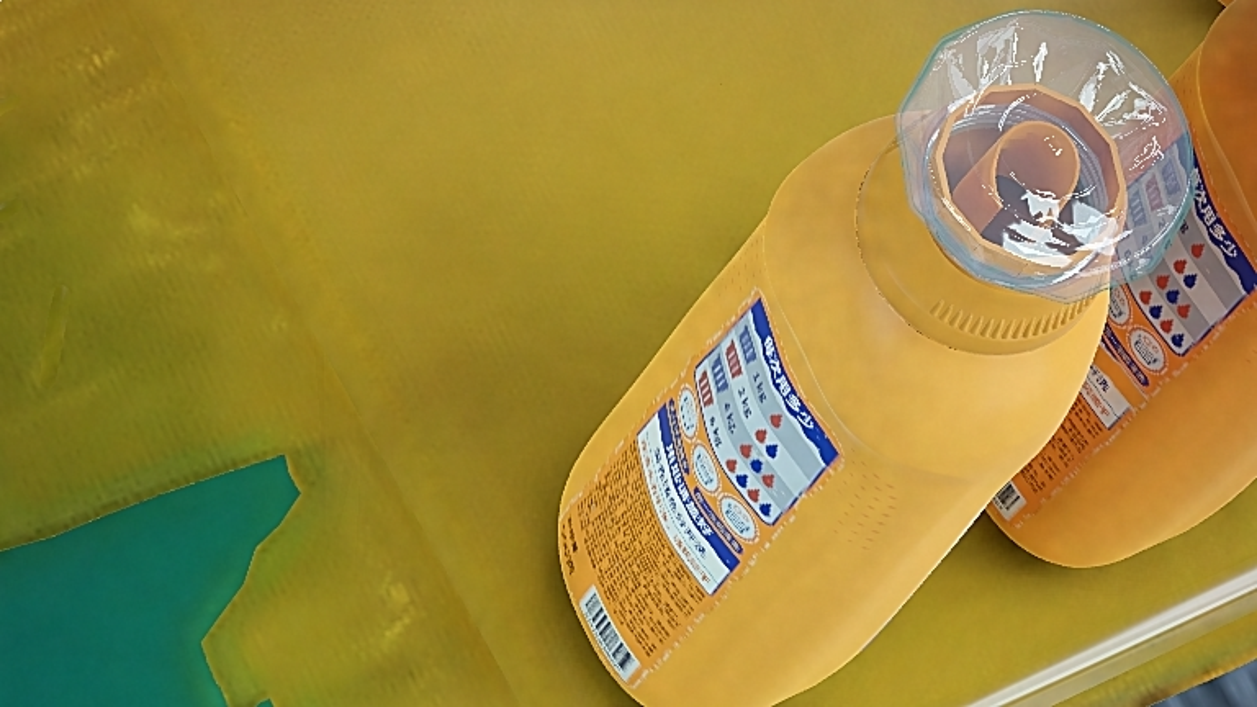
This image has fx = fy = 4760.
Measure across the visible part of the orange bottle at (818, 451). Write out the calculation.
Real span ≈ 8.6 cm
Edge pixels: (673, 332), (945, 555)
Span in the image = √((945 − 673)² + (555 − 332)²) = 352 px
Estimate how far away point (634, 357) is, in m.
1.278
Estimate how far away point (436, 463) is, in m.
1.253
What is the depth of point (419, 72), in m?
1.293
